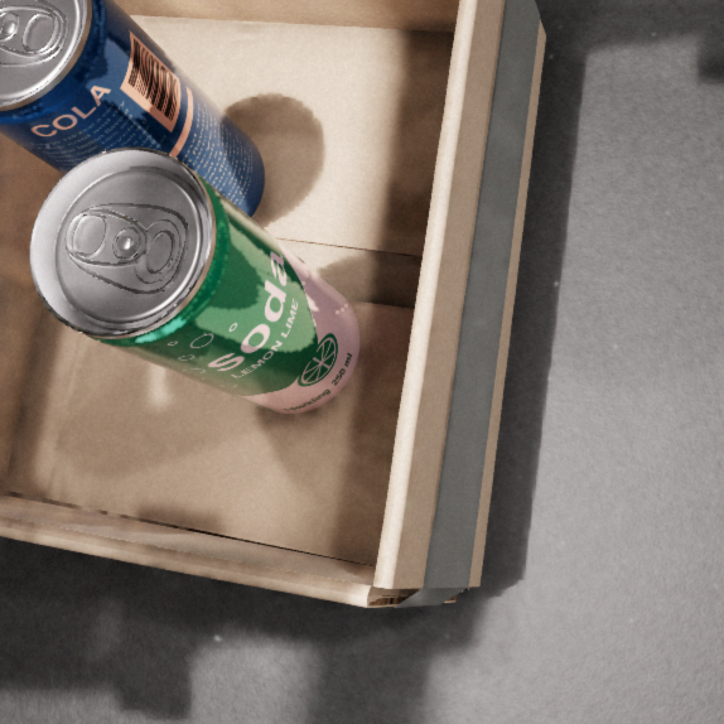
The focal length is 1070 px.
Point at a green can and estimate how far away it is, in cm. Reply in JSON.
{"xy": [204, 308], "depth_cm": 27.9}
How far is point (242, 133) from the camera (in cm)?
40.3
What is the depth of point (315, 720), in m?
0.380
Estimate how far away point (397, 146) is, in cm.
40.9
